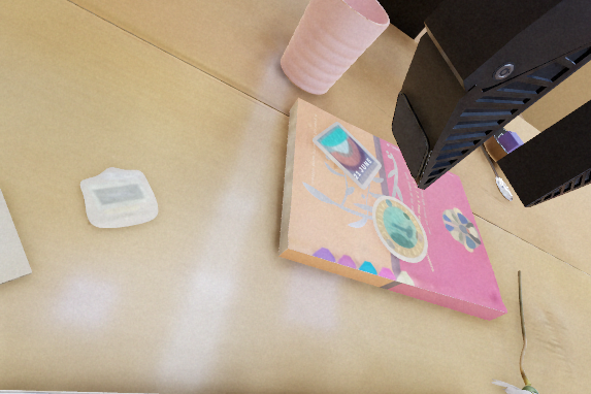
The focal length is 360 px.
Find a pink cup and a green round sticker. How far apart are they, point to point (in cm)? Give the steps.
Pink cup: at (342, 31), depth ≈ 32.9 cm
Green round sticker: at (413, 244), depth ≈ 30.6 cm
Gap in the image plane ≈ 20.1 cm
Depth gap = 32.9 - 30.6 = 2.3 cm
Distance = √(gap in the image plane² + depth gap²) = √(20.1² + 2.3²) = 20.2 cm
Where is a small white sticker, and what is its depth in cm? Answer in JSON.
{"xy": [113, 187], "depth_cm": 20.8}
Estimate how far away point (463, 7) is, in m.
0.089
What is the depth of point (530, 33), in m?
0.077
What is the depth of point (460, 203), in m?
0.397
